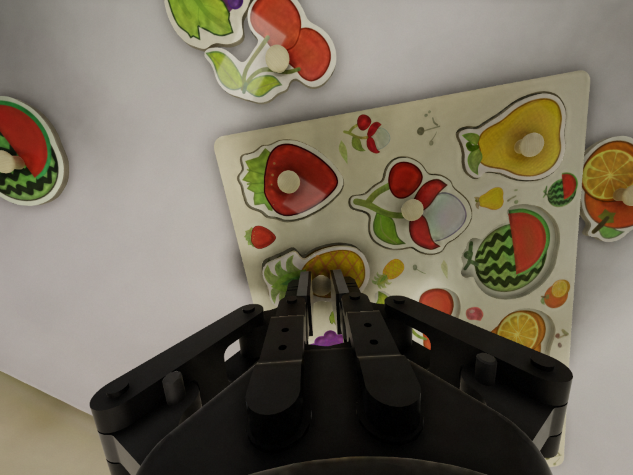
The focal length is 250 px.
**How far would I have to move to get from the point at <198, 365> to the point at <552, 11> in a straight line?
1. 15.8 cm 2. 10.1 cm 3. 24.8 cm 4. 38.8 cm**
3

**How far would I have to move to get from the point at <251, 450> to the point at <542, 388> in a straight line?
1. 7.3 cm 2. 29.5 cm 3. 59.6 cm 4. 14.6 cm**
1

**How far would I have to move to get from the point at <436, 398> to the point at <170, 156> in a straight line?
1. 4.5 cm 2. 9.0 cm 3. 17.9 cm**
3

**Give me the range from the camera to the point at <198, 365>.
1. 5.0 cm 2. 8.1 cm**
2

**depth from camera for the point at <170, 156>
1. 3.6 cm 2. 7.5 cm 3. 15.7 cm**
3

